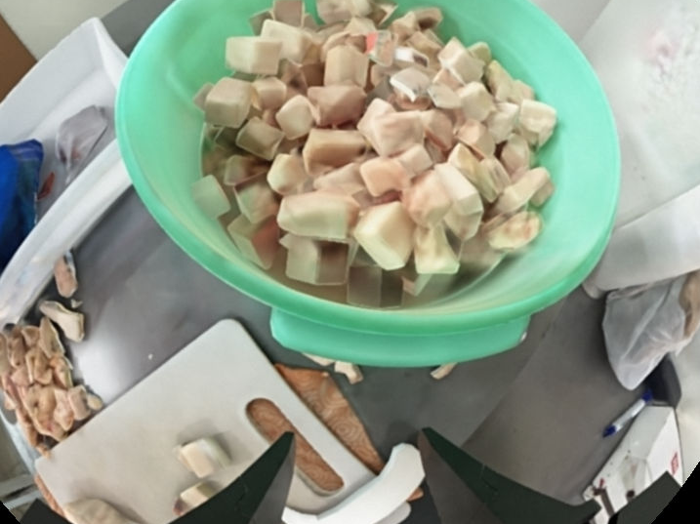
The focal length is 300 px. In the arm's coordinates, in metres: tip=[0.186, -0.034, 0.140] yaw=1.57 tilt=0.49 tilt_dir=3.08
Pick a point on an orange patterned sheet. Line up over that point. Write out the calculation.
Orange patterned sheet: at (341, 421)
Going straight down, the gripper lands at: (343, 383)
Offset right in the picture ≈ -0.002 m
Offset up in the picture ≈ -0.030 m
Picture right, in the arm's axes = (cos(yaw), sin(yaw)) = (cos(1.57), sin(1.57)) = (0.001, 1.000)
Picture up, in the arm's axes = (-sin(yaw), cos(yaw)) = (-1.000, 0.001)
Move = offset right * picture right + offset up * picture up = -0.002 * (0.001, 1.000) + (-0.030) * (-1.000, 0.001) = (0.030, -0.002) m
Goal = tip + move = (0.186, -0.034) + (0.030, -0.002) = (0.216, -0.036) m
Distance to move = sqrt(0.030^2 + (-0.002)^2) = 0.030 m
Lined up already (within 0.02 m)? 0.030 >= 0.02, so no
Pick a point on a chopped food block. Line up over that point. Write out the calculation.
Chopped food block: at (331, 203)
Going straight down, the gripper lands at: (343, 383)
Offset right in the picture ≈ -0.012 m
Offset up in the picture ≈ 0.097 m
Picture right, in the arm's axes = (cos(yaw), sin(yaw)) = (cos(1.57), sin(1.57)) = (0.001, 1.000)
Picture up, in the arm's axes = (-sin(yaw), cos(yaw)) = (-1.000, 0.001)
Move = offset right * picture right + offset up * picture up = -0.012 * (0.001, 1.000) + 0.097 * (-1.000, 0.001) = (-0.097, -0.012) m
Goal = tip + move = (0.186, -0.034) + (-0.097, -0.012) = (0.089, -0.046) m
Distance to move = sqrt((-0.097)^2 + (-0.012)^2) = 0.098 m
Lined up already (within 0.02 m)? 0.098 >= 0.02, so no
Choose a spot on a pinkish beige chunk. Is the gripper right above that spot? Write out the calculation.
Pinkish beige chunk: at (380, 50)
Going straight down, the gripper lands at: (343, 383)
Offset right in the picture ≈ 0.017 m
Offset up in the picture ≈ 0.206 m
Picture right, in the arm's axes = (cos(yaw), sin(yaw)) = (cos(1.57), sin(1.57)) = (0.001, 1.000)
Picture up, in the arm's axes = (-sin(yaw), cos(yaw)) = (-1.000, 0.001)
Move = offset right * picture right + offset up * picture up = 0.017 * (0.001, 1.000) + 0.206 * (-1.000, 0.001) = (-0.206, 0.017) m
Goal = tip + move = (0.186, -0.034) + (-0.206, 0.017) = (-0.020, -0.017) m
Distance to move = sqrt((-0.206)^2 + 0.017^2) = 0.207 m
Lined up (within 0.02 m)? 0.207 >= 0.02, so no
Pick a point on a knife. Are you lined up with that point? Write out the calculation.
Knife: at (374, 504)
Going straight down, the gripper lands at: (343, 383)
Offset right in the picture ≈ 0.023 m
Offset up in the picture ≈ -0.102 m
Picture right, in the arm's axes = (cos(yaw), sin(yaw)) = (cos(1.57), sin(1.57)) = (0.001, 1.000)
Picture up, in the arm's axes = (-sin(yaw), cos(yaw)) = (-1.000, 0.001)
Move = offset right * picture right + offset up * picture up = 0.023 * (0.001, 1.000) + (-0.102) * (-1.000, 0.001) = (0.102, 0.023) m
Goal = tip + move = (0.186, -0.034) + (0.102, 0.023) = (0.288, -0.011) m
Distance to move = sqrt(0.102^2 + 0.023^2) = 0.105 m
Lined up (within 0.02 m)? 0.105 >= 0.02, so no
